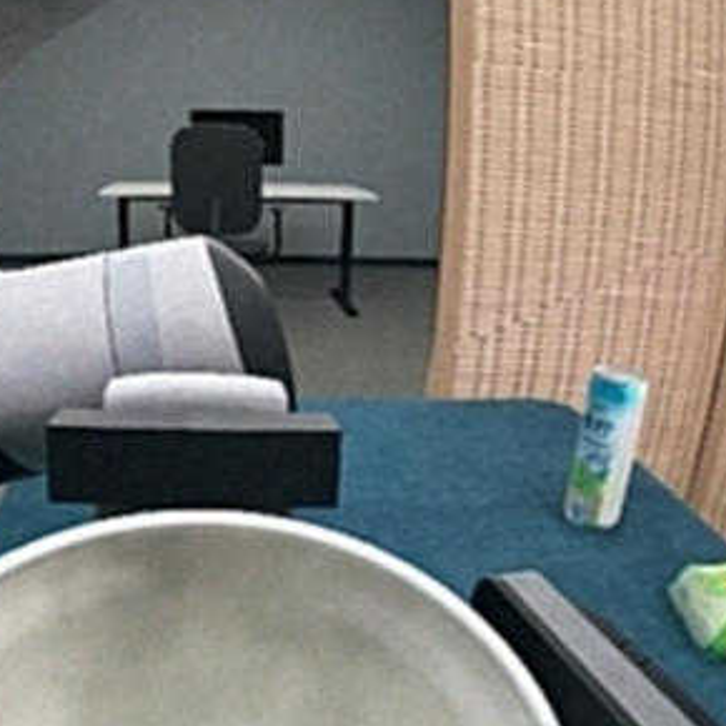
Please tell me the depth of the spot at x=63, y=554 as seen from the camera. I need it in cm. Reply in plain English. The depth of the spot at x=63, y=554 is 7.2 cm.
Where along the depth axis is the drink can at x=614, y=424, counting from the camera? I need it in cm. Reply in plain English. The camera sees the drink can at x=614, y=424 at a depth of 63.3 cm.
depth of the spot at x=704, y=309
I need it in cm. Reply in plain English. Along the camera's viewing axis, the spot at x=704, y=309 is 106.6 cm out.
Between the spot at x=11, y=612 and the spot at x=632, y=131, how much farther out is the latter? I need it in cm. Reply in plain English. Compared with the spot at x=11, y=612, the spot at x=632, y=131 is farther from the lens by 89.1 cm.
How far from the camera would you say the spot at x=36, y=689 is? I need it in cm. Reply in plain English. From the viewpoint of this photo, the spot at x=36, y=689 is 7.9 cm away.
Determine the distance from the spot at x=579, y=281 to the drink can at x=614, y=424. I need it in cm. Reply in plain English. In the real scene, the spot at x=579, y=281 and the drink can at x=614, y=424 are separated by 42.2 cm, point to point.
